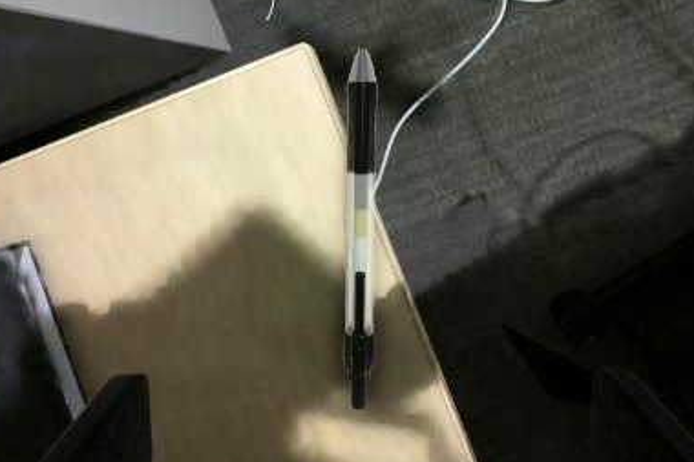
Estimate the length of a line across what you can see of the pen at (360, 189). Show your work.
True size ≈ 14.3 cm
Endpoints: (359, 408), (361, 43)
Apparent size = sqrt((361 - 359)^2 + (408 - 43)^2) = 365 px
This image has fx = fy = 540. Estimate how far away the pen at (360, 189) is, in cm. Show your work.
Depth = focal length * true size / apparent size = 540 * 14.3 / 365 = 21.2 cm
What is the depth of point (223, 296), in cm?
21.8
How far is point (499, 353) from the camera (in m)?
1.026
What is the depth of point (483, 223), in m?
0.987
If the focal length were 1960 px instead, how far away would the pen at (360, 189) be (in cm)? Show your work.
Depth = focal length * true size / apparent size = 1960 * 14.3 / 365 = 76.8 cm
